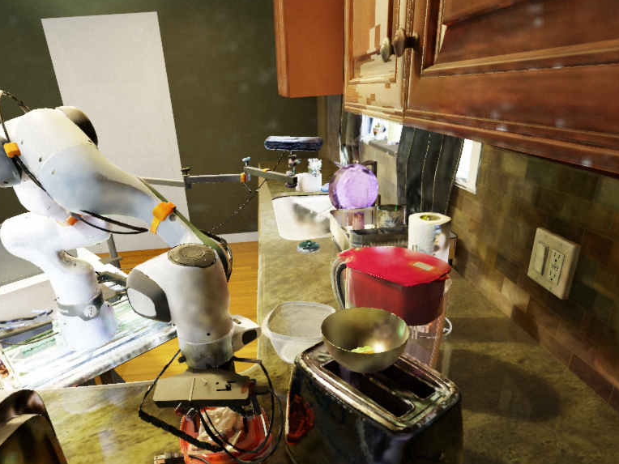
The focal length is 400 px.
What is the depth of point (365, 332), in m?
0.619
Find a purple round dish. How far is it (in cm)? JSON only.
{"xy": [351, 174], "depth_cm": 150.3}
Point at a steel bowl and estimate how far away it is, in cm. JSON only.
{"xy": [389, 334], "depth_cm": 59.8}
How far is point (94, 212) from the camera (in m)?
0.672
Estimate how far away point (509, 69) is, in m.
0.304
